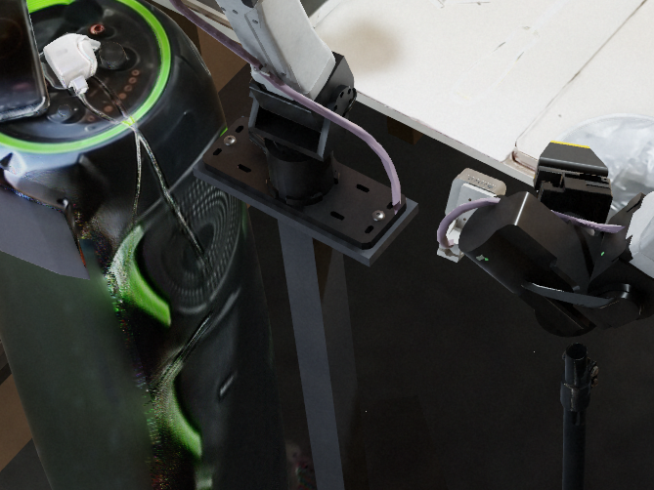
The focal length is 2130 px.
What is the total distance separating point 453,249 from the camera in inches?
70.62

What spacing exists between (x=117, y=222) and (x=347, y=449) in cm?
41.3

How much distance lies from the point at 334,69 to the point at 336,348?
1.295 feet

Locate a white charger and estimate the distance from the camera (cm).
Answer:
(80, 65), 211.7 cm

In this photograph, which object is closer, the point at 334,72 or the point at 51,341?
the point at 334,72

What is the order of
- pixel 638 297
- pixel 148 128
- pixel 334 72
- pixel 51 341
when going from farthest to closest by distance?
pixel 51 341 → pixel 148 128 → pixel 334 72 → pixel 638 297

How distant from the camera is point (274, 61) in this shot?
1848 millimetres

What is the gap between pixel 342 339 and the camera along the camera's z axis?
2207mm

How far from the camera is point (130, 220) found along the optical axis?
2.114 metres

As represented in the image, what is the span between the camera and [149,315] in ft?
7.298

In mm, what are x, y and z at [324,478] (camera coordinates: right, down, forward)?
(-3, 264, 2403)

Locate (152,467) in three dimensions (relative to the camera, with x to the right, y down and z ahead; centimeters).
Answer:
(-20.0, 25.5, 244.1)

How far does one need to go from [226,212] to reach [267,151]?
0.283 meters

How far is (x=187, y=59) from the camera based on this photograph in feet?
7.024

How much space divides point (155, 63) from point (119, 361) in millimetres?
344

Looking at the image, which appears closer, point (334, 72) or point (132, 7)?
point (334, 72)

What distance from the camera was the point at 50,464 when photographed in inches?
102.59

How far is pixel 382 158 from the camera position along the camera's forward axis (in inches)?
75.20
